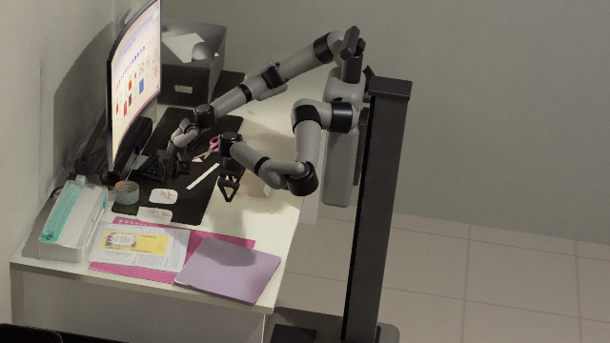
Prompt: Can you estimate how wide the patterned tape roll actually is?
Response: 0.08 m

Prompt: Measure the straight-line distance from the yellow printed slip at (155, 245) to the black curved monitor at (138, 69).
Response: 0.67 m

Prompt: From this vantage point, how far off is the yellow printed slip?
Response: 4.11 m

